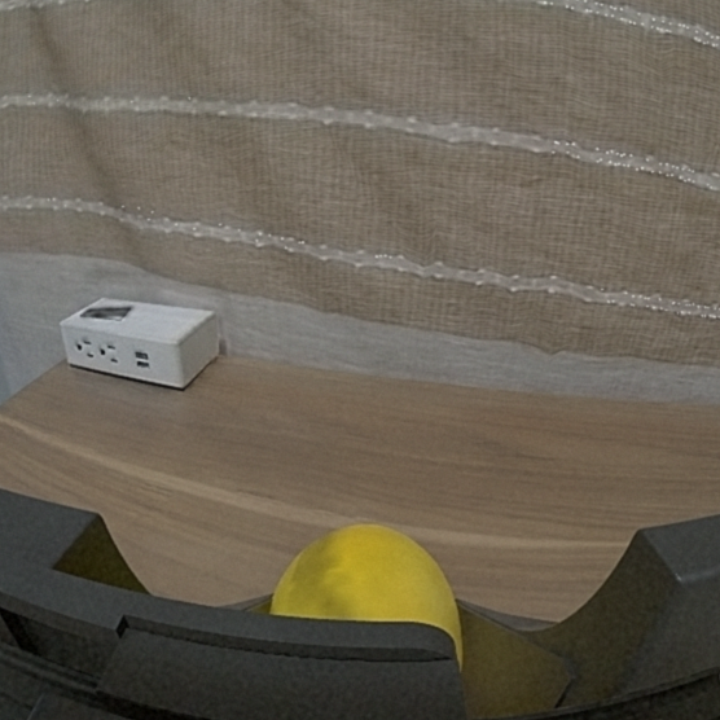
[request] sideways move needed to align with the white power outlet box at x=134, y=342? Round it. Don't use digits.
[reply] Twenty centimetres to the left.
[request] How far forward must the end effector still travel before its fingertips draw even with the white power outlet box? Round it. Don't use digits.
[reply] Twenty-four centimetres.
